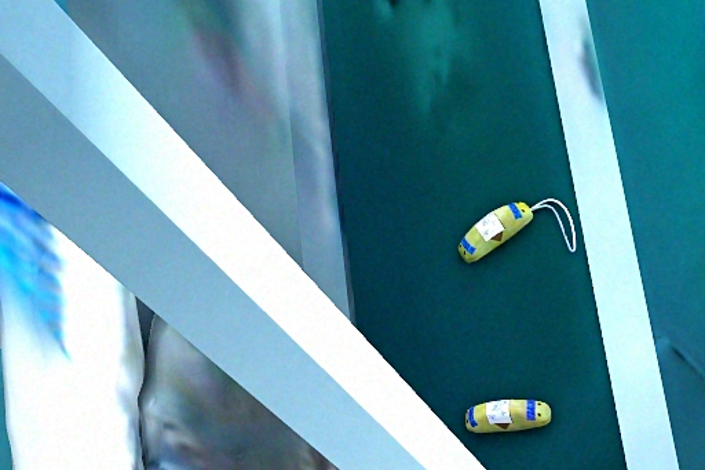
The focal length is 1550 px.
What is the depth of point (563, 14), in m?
1.815
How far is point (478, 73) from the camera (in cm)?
183.3
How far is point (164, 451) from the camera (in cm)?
161.2
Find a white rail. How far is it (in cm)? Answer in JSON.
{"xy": [570, 29], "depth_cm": 180.3}
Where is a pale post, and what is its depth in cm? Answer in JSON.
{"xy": [72, 155], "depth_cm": 51.3}
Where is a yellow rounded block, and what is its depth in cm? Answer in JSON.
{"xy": [490, 237], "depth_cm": 171.1}
